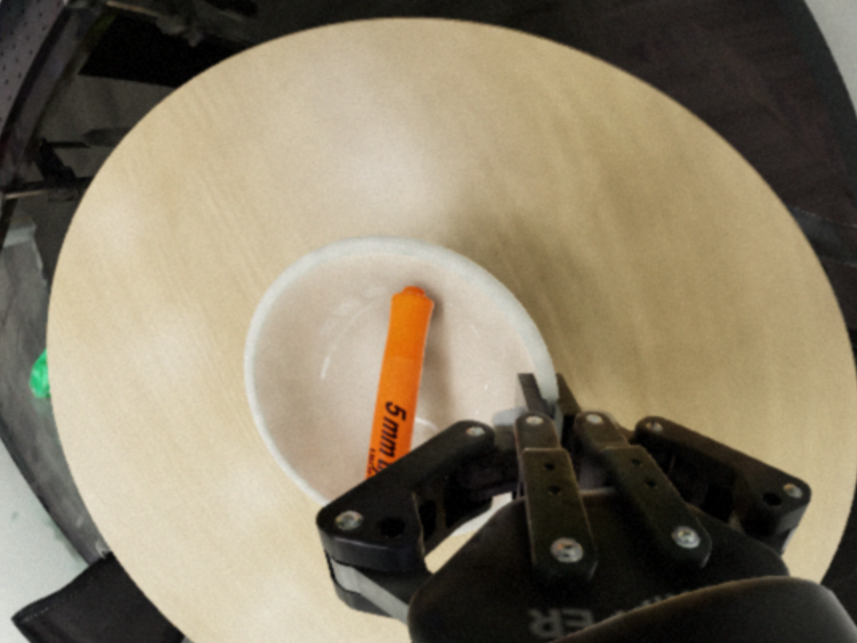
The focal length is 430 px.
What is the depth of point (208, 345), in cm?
28.2
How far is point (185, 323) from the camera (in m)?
0.278
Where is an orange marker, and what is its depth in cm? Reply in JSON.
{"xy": [401, 390], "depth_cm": 17.3}
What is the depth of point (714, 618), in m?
0.036
